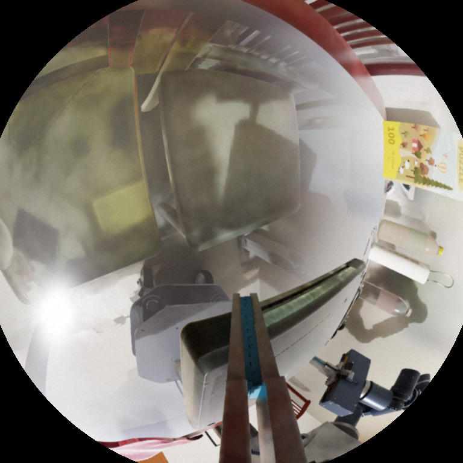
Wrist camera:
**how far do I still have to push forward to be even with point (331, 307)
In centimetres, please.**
around 5.2 centimetres

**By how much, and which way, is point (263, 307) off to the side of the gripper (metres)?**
right 0.015 metres

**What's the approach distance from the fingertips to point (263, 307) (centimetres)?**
around 2.1 centimetres

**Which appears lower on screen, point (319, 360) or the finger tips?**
point (319, 360)

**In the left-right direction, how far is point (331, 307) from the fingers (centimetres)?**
right 10.3 centimetres

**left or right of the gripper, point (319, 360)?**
right

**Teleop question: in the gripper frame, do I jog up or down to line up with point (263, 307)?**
down

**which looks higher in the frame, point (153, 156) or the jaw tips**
point (153, 156)

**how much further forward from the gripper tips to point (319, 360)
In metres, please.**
around 0.106 metres

